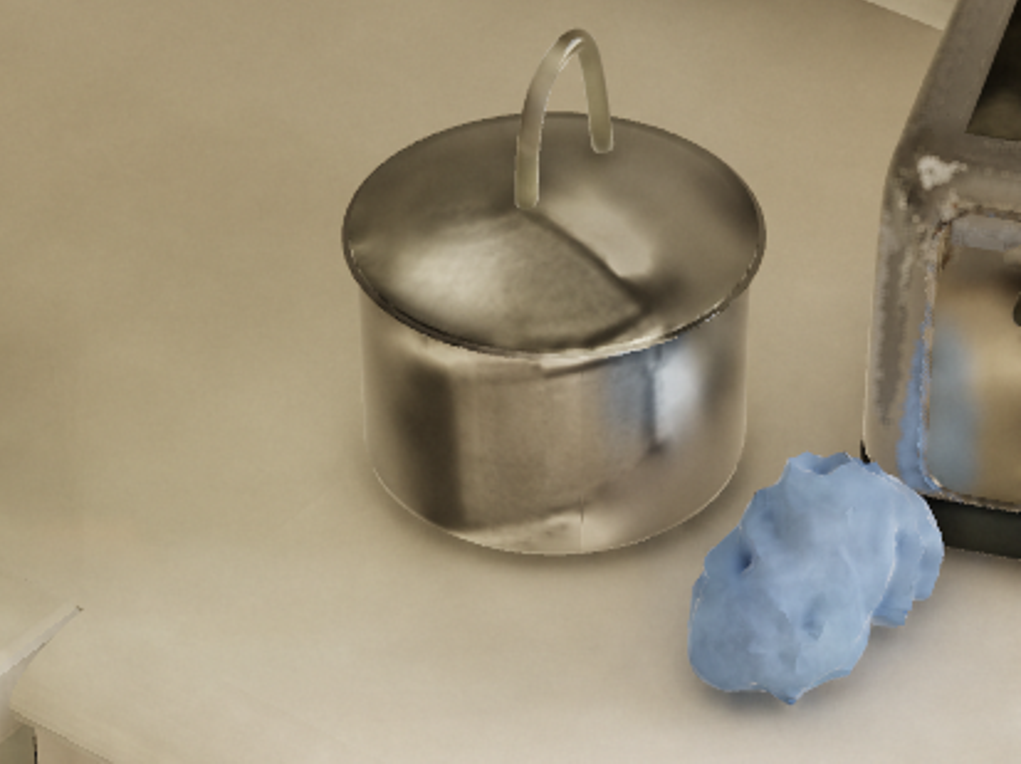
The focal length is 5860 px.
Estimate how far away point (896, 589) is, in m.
2.367
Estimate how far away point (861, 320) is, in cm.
256.3
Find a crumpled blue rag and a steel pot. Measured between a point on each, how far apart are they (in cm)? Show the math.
Crumpled blue rag: pixel (775, 587), depth ~ 233.4 cm
Steel pot: pixel (629, 419), depth ~ 239.2 cm
Difference in the image plane ~ 8.4 cm
Depth difference = 239.2 - 233.4 = 5.8 cm
Distance = sqrt(difference in the image plane**2 + depth difference**2) = sqrt(8.4**2 + 5.8**2) = 10.2 cm
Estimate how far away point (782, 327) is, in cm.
256.1
